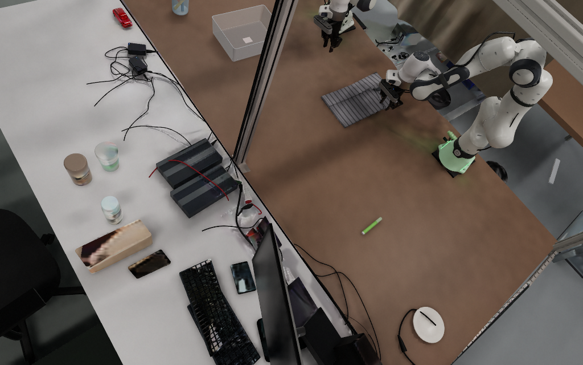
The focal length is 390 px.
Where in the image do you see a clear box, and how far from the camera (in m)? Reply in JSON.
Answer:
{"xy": [244, 27], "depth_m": 2.132}

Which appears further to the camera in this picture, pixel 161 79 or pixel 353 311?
pixel 161 79

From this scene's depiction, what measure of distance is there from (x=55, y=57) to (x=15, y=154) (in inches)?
20.29

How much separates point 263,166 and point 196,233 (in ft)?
1.41

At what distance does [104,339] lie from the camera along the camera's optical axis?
4.265 feet

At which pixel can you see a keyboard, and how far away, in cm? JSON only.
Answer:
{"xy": [208, 305], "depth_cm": 138.8}

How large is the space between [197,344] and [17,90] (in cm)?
128.3

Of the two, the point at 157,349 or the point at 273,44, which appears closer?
the point at 273,44

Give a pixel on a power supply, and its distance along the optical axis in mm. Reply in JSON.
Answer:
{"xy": [196, 189], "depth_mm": 1583}

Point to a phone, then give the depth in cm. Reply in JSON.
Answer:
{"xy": [244, 274], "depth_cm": 150.3}

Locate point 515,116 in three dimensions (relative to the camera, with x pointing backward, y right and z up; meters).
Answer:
(-1.614, 0.927, 0.272)

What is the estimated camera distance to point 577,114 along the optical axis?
8.273 feet

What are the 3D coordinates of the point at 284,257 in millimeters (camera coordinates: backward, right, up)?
(-1585, -29, -304)

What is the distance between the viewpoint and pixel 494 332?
2470 mm

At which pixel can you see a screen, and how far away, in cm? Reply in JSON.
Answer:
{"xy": [284, 348], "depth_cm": 108.5}

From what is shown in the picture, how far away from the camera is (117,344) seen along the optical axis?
4.265 feet

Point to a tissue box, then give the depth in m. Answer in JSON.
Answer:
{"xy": [125, 235], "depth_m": 1.376}

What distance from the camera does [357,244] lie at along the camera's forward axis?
1.69 metres

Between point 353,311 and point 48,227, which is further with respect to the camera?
point 48,227

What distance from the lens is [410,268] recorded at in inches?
67.04

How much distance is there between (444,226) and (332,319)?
0.73 metres

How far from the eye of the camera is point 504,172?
305.7cm

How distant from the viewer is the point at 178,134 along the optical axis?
1.73 meters
